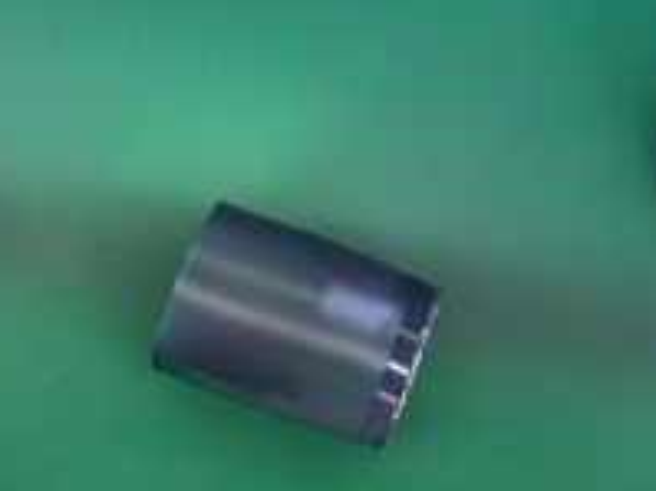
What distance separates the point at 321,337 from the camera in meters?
0.59

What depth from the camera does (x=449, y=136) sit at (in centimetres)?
69.1

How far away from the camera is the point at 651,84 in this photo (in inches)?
27.78

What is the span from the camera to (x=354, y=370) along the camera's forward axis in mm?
589

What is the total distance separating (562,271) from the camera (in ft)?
2.21

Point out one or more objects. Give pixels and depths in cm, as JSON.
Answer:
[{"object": "dark grey cylinder", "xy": [311, 341], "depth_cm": 58.9}]

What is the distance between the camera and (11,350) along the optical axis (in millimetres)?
650

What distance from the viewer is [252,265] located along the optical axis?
0.59 metres
